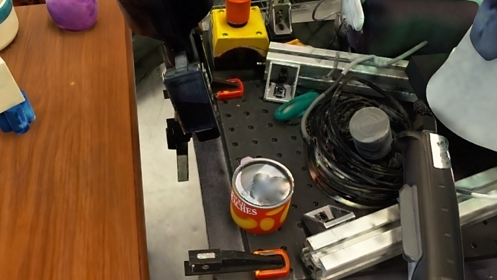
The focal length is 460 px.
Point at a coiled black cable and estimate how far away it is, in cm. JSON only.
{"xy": [353, 185], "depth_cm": 51.6}
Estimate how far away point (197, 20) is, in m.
0.35
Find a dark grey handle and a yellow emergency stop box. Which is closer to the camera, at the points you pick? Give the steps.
Dark grey handle: at (424, 175), depth ≈ 45.8 cm
Yellow emergency stop box: at (238, 24), depth ≈ 65.2 cm
Compare the depths: 45.8 < 65.2
Answer: dark grey handle
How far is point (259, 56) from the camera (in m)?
0.68
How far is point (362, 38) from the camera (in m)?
0.65
